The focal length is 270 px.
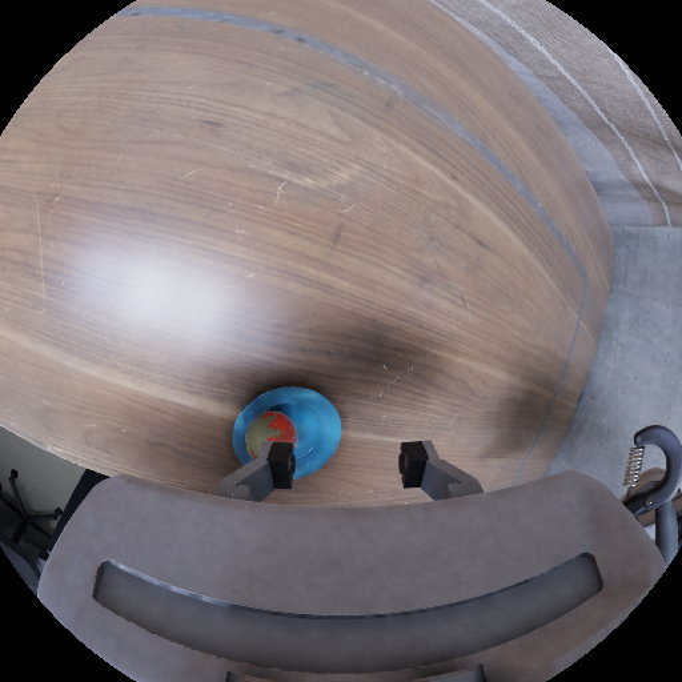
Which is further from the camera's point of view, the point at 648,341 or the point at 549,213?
the point at 648,341

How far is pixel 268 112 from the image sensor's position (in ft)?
0.54

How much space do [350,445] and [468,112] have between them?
1.362 feet

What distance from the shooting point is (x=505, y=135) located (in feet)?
0.83

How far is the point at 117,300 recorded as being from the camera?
0.16 meters

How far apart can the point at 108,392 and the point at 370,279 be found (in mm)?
250

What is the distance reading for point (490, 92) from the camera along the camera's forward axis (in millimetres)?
231

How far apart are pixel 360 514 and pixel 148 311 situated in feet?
0.65

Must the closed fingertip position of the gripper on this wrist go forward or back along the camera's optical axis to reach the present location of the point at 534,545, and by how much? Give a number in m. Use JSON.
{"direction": "back", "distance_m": 0.079}

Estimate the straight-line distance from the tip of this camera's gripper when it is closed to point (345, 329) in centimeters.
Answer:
12.5

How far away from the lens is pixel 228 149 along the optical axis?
16.4cm

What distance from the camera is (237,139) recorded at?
164mm

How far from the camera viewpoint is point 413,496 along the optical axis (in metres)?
0.33

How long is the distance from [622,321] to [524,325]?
1.672 ft

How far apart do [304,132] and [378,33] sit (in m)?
0.19

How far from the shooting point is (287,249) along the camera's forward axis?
0.20m

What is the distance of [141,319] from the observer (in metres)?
0.17

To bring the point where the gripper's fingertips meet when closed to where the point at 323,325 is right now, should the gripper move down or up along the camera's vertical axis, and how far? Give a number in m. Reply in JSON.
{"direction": "up", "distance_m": 0.068}

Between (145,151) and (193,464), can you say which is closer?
(145,151)

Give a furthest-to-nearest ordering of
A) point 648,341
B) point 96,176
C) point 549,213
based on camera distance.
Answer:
point 648,341 → point 549,213 → point 96,176

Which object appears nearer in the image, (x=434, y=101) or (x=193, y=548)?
(x=193, y=548)

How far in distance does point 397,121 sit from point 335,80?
0.07 m

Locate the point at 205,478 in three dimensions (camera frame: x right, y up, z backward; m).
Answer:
(-0.130, -0.132, -0.218)

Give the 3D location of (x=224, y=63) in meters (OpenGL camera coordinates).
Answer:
(-0.102, 0.242, -0.134)

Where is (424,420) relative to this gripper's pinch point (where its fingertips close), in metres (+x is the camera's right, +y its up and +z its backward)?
(0.093, -0.036, -0.169)

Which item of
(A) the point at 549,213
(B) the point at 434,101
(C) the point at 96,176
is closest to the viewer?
(C) the point at 96,176

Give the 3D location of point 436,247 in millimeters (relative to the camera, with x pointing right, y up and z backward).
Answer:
(94, 93, -250)
